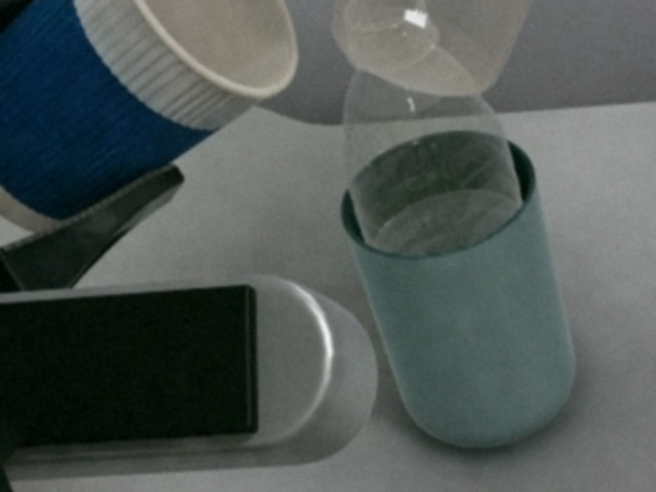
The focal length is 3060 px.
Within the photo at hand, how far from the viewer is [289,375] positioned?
492mm

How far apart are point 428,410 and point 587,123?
0.200 meters

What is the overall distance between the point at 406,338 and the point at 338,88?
0.258 m

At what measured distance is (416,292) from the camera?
1.086 metres

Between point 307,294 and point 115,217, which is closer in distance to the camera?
point 307,294

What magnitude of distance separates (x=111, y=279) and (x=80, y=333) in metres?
0.777

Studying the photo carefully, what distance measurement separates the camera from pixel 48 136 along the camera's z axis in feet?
2.953

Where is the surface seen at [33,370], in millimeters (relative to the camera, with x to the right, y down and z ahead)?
(-48, 20, 496)

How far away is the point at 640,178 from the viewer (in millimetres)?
1244

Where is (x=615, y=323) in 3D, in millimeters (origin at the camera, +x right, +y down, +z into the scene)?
(111, 30, 1178)

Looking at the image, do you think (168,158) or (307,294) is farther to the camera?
(168,158)

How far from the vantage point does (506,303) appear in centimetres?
109.3

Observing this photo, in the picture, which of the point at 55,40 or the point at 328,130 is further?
the point at 328,130

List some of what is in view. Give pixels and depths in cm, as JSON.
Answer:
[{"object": "blue sleeved cup", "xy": [65, 70], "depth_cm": 88.9}, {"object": "teal cup", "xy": [474, 330], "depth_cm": 109.5}]

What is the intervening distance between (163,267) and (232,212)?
0.133 ft

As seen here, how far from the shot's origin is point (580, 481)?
3.662 ft

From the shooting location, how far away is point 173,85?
0.877 meters

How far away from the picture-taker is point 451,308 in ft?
3.570
